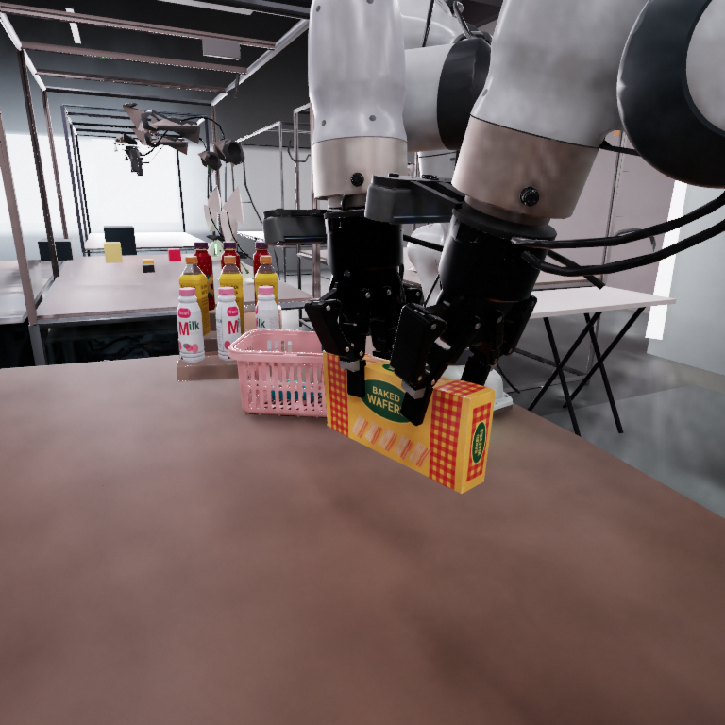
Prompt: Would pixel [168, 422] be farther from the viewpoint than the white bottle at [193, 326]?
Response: No

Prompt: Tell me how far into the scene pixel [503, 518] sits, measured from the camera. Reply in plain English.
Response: About 775 millimetres from the camera.

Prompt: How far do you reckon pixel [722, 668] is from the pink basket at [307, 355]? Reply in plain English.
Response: My estimate is 782 millimetres.

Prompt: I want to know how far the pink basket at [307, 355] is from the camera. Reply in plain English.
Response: I'd estimate 1052 millimetres.

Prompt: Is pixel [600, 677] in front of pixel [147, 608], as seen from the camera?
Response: Yes

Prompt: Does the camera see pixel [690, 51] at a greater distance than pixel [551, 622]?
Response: No

